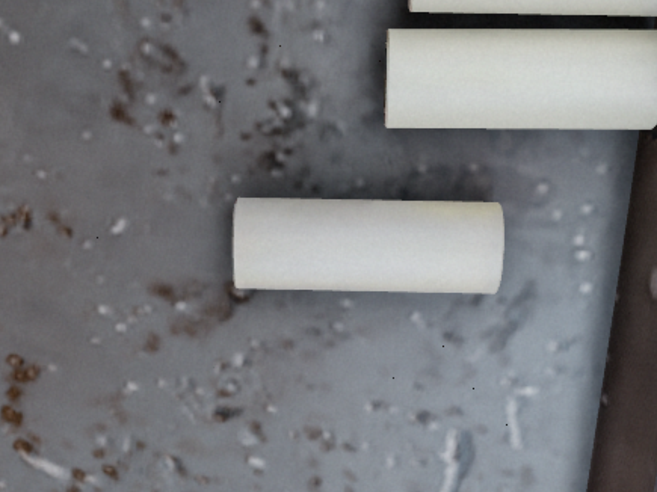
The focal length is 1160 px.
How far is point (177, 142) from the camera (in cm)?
28.8
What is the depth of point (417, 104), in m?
0.261
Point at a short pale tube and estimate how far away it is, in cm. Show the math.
Location: (336, 231)
Edges: (232, 242), (504, 248)
Apparent size = sqrt((504 - 232)^2 + (248 - 242)^2) = 272 px
Physical size ≈ 6.4 cm
Distance = focal length * physical size / apparent size = 1160 * 6.4 / 272 = 27.3 cm
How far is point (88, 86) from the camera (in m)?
0.283
